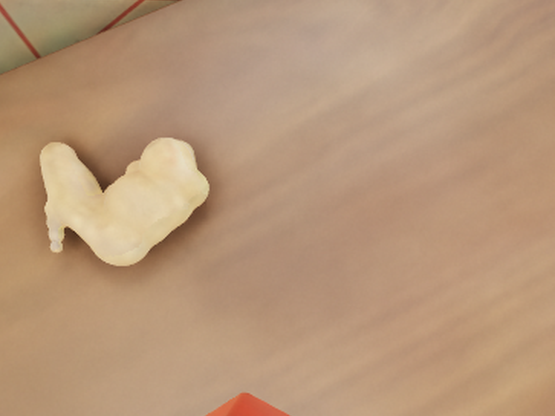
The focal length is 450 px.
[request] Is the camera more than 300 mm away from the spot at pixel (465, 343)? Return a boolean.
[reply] False
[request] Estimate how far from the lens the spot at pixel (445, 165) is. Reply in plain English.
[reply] The distance from the camera to the spot at pixel (445, 165) is 172 mm.
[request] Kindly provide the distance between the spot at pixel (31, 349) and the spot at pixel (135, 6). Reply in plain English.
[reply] The spot at pixel (31, 349) and the spot at pixel (135, 6) are 138 mm apart.
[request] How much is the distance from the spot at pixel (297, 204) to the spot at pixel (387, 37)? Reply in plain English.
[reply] The vector from the spot at pixel (297, 204) to the spot at pixel (387, 37) has a length of 79 mm.
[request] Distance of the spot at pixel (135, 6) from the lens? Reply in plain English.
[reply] The distance from the camera to the spot at pixel (135, 6) comes out to 192 mm.
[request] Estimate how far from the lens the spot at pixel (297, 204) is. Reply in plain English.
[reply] From the lens, the spot at pixel (297, 204) is about 170 mm away.
